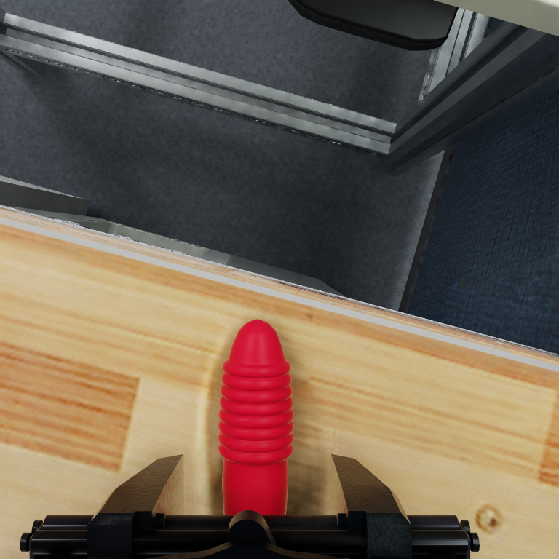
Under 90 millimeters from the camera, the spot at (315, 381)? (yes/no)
No.

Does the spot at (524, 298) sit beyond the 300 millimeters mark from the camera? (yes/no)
Yes.

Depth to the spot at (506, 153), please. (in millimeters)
Approx. 560 millimeters.

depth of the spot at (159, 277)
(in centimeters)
Approx. 21.1 centimeters.

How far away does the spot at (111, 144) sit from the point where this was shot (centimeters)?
Approx. 94.0 centimeters.

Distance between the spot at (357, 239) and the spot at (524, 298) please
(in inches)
Approx. 20.4 inches.

